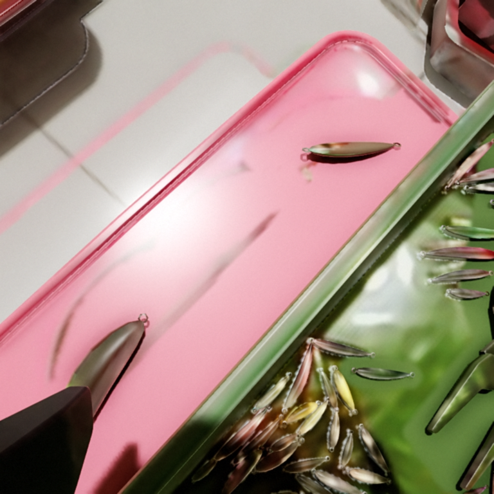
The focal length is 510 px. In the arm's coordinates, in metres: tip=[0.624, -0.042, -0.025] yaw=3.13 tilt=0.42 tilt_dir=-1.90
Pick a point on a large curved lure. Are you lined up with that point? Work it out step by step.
Large curved lure: pixel (98, 368)
Spot straight below the gripper: (251, 381)
Error right in the image ≈ -0.054 m
Error up in the image ≈ 0.004 m
Image right, in the arm's axes = (cos(yaw), sin(yaw)) = (cos(3.13), sin(3.13)) = (-1.000, 0.012)
Image up, in the arm's axes = (-sin(yaw), cos(yaw)) = (-0.012, -1.000)
Move = error right × image right + error up × image up = -0.054 × (-1.000, 0.012) + 0.004 × (-0.012, -1.000) = (0.054, -0.005) m
Target = tip + move = (0.624, -0.042) + (0.054, -0.005) = (0.678, -0.047) m
Distance to move = √(0.054² + (-0.005)²) = 0.054 m
Lined up (within 0.02 m)? 0.054 ≥ 0.02, so no
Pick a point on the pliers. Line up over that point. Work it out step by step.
Pliers: pixel (469, 383)
Spot straight below the gripper: (251, 381)
Error right in the image ≈ 0.091 m
Error up in the image ≈ -0.004 m
Image right, in the arm's axes = (cos(yaw), sin(yaw)) = (cos(3.13), sin(3.13)) = (-1.000, 0.012)
Image up, in the arm's axes = (-sin(yaw), cos(yaw)) = (-0.012, -1.000)
Move = error right × image right + error up × image up = 0.091 × (-1.000, 0.012) + (-0.004) × (-0.012, -1.000) = (-0.091, 0.005) m
Target = tip + move = (0.624, -0.042) + (-0.091, 0.005) = (0.533, -0.037) m
Distance to move = √((-0.091)² + 0.005²) = 0.091 m
Lined up before the move (within 0.02 m)? 0.091 ≥ 0.02, so no
